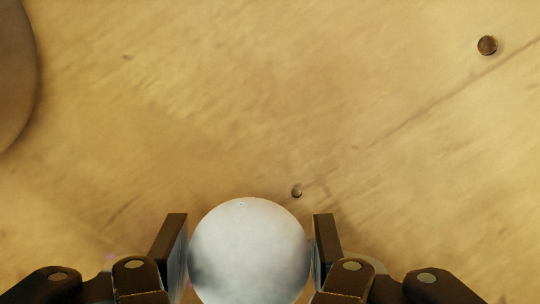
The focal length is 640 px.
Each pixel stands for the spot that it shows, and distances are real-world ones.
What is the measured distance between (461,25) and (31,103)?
0.160 metres

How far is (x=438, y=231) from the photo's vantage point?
0.827 feet

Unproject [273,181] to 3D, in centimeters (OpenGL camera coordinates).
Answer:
(0.2, -1.1, -24.7)

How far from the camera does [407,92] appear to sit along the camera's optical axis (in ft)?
0.779

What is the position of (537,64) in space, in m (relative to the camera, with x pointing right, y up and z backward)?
(0.098, 0.032, -0.234)

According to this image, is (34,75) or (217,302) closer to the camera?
(217,302)

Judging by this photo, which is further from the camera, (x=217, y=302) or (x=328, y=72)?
(x=328, y=72)

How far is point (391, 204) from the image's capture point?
0.249 m

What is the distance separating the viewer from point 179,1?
23.0cm

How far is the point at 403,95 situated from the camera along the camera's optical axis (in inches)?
9.36

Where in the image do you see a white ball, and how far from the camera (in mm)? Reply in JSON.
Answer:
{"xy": [252, 267], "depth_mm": 186}

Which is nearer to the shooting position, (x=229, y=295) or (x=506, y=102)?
(x=229, y=295)

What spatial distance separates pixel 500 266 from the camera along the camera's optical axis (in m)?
0.256

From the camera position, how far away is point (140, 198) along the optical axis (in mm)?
250

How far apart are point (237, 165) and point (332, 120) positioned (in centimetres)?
4.0

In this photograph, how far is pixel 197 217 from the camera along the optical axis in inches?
9.90

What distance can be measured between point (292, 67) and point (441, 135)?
6.2 centimetres

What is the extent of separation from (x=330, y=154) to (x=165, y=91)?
6.6 cm
